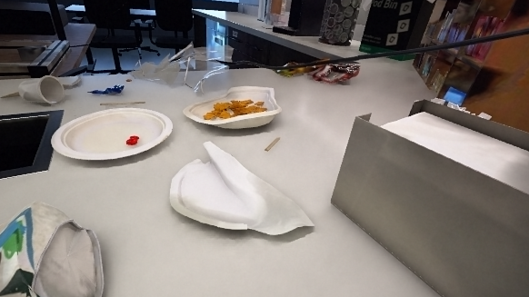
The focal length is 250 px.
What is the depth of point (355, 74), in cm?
72.4
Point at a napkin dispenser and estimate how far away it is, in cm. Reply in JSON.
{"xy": [436, 205], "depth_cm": 19.6}
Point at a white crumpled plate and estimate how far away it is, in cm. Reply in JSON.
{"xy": [257, 208], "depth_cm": 26.8}
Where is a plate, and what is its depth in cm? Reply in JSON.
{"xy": [104, 136], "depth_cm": 37.1}
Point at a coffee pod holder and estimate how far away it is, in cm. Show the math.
Pixel: (336, 28)
Endpoints: (323, 12), (357, 18)
Size in pixels = sqrt((357 - 323)**2 + (18 - 12)**2) = 35 px
True size ~ 18.8 cm
Depth = focal length * true size / size in pixels = 250 * 18.8 / 35 = 134.3 cm
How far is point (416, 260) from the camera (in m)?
0.220
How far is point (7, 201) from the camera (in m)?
0.254
